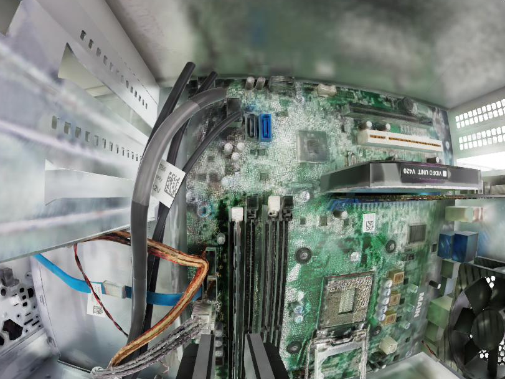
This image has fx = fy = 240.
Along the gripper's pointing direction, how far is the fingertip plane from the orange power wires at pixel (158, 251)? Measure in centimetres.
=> 1.1
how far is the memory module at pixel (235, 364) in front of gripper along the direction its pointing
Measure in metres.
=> 0.021
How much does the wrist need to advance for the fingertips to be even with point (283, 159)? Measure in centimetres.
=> 5.2
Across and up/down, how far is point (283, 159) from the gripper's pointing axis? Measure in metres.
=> 0.036 right, 0.101 up
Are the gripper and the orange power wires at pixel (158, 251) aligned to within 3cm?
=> Nope.
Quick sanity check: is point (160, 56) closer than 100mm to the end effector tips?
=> Nope.
